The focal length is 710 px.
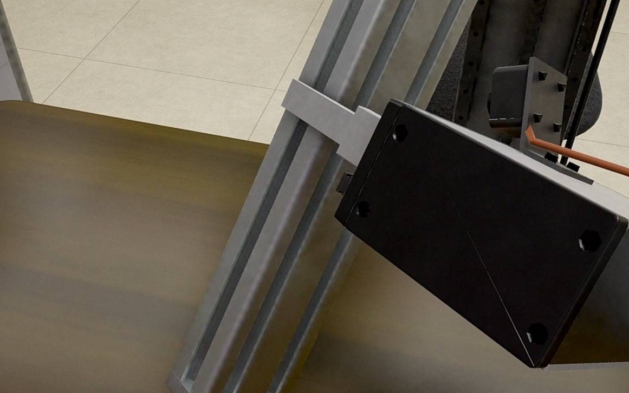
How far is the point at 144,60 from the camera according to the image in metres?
2.129

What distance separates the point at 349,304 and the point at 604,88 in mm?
1752

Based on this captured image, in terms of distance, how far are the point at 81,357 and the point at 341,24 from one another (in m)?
0.320

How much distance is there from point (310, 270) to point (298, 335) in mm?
46

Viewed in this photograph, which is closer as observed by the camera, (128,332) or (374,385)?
(374,385)

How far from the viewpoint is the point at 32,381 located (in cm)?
48.8

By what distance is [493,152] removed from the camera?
7.62 inches

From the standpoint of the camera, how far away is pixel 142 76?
2068mm

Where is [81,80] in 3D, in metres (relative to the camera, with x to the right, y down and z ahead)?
(-0.672, -0.334, 2.050)

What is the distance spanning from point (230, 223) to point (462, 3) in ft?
1.067

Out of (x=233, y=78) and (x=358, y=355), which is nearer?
(x=358, y=355)

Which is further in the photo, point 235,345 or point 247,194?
point 247,194

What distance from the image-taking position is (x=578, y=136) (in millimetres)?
1875

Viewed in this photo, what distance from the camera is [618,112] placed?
1.955 metres

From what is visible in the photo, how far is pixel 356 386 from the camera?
48.6 cm

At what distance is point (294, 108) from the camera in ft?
1.020

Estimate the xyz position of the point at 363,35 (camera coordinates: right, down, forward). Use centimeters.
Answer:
(2.1, -6.8, 29.9)

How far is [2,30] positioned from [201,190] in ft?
1.308

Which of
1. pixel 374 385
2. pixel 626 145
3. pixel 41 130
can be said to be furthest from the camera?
pixel 626 145

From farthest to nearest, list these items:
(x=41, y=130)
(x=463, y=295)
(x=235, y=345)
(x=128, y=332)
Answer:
(x=41, y=130) > (x=128, y=332) > (x=235, y=345) > (x=463, y=295)

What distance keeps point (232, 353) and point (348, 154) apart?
117 mm

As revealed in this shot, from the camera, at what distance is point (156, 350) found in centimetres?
50.6

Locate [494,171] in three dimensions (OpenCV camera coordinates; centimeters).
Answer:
(4.9, -0.7, 19.2)
